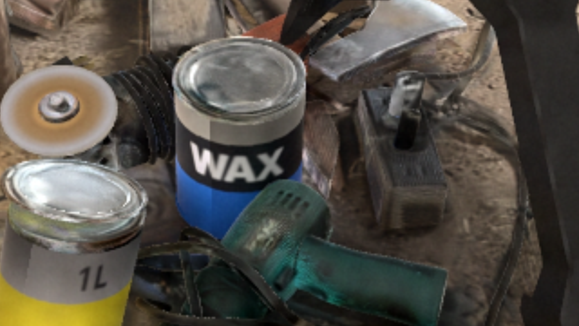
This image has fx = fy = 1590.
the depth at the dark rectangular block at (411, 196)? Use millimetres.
1170 mm.
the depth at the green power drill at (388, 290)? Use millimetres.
1092 mm.
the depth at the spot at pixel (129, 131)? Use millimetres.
1188 mm.
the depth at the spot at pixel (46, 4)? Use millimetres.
1368 mm.
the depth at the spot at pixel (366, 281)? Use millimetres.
1093 mm.
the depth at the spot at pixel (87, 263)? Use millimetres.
1028 mm.
